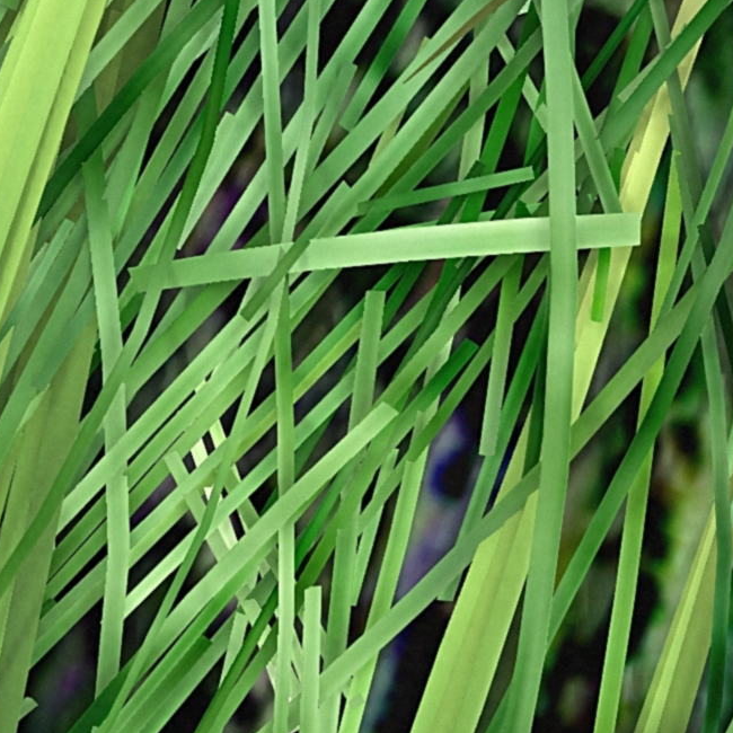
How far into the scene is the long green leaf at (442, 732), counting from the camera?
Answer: 24.0 cm
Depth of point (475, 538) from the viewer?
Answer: 23.9 cm
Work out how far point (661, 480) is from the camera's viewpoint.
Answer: 24.1 cm
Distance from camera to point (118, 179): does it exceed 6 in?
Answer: yes
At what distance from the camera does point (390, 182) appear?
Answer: 24.1 cm
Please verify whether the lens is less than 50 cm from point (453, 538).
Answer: yes
